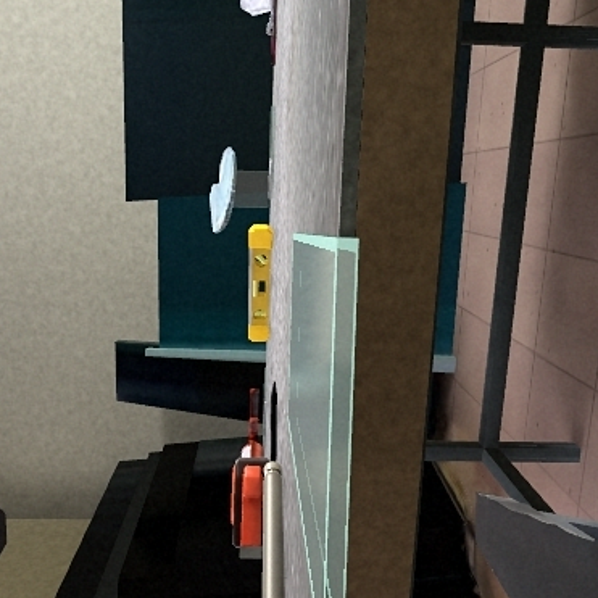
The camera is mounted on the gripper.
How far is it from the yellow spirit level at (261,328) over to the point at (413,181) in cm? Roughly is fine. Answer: 89 centimetres
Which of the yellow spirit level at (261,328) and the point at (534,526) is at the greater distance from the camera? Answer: the yellow spirit level at (261,328)
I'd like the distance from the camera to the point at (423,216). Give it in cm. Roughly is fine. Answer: 14 centimetres
